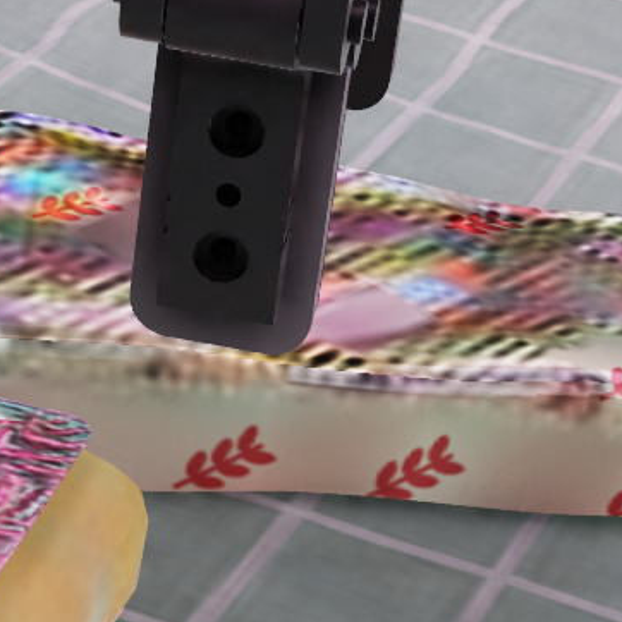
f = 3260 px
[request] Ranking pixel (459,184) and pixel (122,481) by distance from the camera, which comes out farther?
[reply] Pixel (459,184)
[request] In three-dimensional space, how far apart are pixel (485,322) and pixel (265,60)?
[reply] 0.228 meters
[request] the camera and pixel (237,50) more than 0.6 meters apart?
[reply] No
